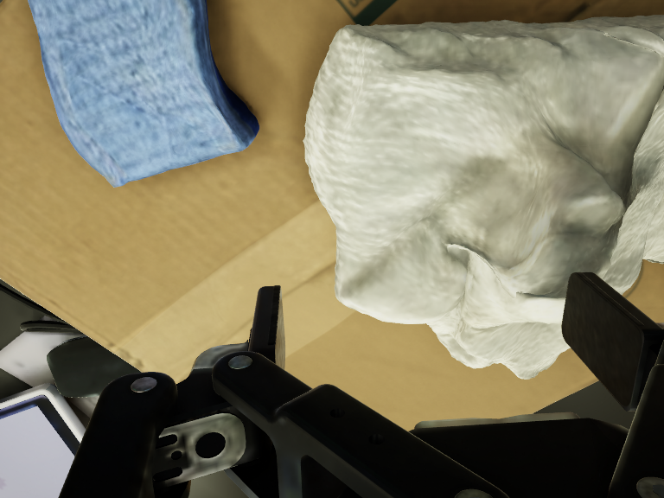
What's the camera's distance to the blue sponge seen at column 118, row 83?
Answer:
about 21.2 cm
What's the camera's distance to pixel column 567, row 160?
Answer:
about 20.8 cm
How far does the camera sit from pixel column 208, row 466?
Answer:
about 11.4 cm
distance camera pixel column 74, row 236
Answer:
about 27.5 cm
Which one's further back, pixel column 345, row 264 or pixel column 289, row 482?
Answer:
pixel column 345, row 264
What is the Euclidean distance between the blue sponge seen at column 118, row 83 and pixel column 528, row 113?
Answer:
about 15.4 cm
